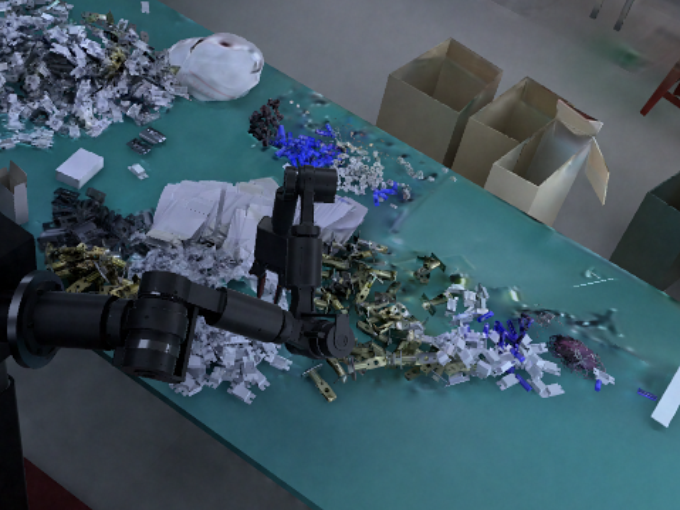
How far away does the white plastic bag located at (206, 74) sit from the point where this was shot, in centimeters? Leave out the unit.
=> 260
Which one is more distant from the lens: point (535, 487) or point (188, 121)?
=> point (188, 121)
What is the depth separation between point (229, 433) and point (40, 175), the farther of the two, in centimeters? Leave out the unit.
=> 43
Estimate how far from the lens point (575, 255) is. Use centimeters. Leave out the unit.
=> 254
